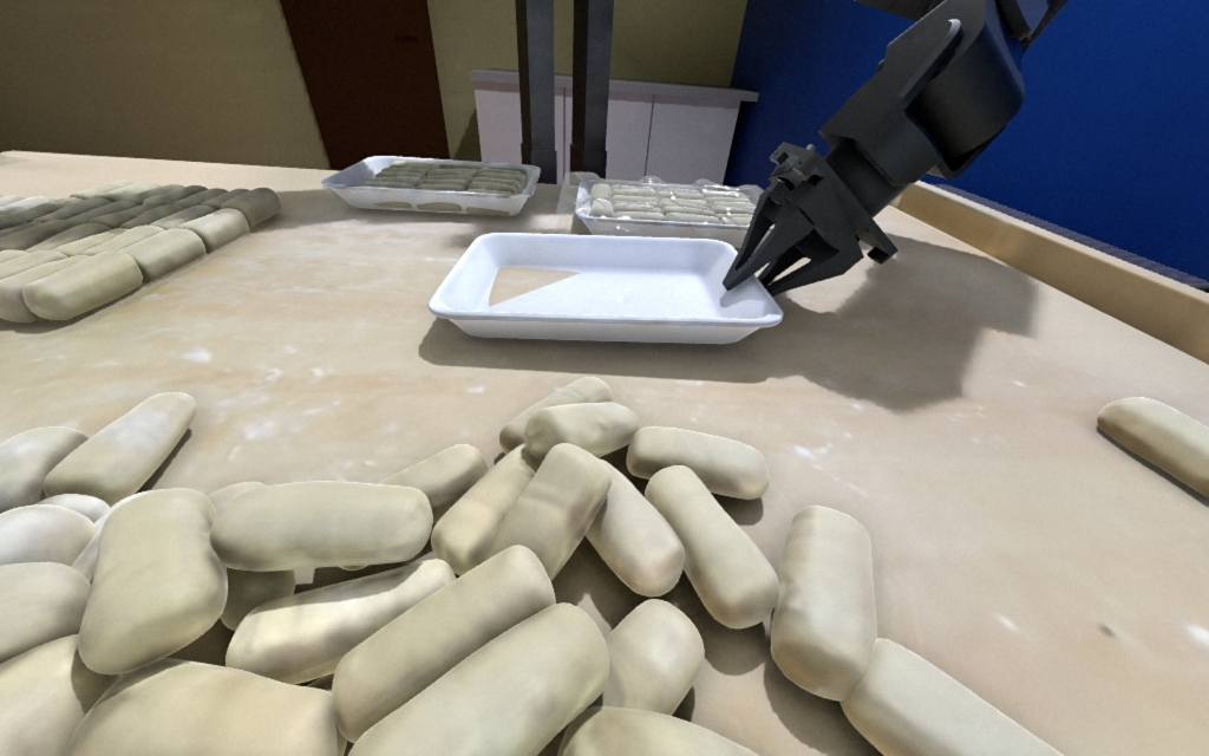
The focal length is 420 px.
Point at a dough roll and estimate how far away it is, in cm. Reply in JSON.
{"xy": [822, 647], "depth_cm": 13.0}
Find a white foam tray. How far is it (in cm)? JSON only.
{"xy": [665, 272], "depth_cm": 40.4}
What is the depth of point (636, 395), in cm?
25.9
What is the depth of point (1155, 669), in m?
0.153
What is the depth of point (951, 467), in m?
0.227
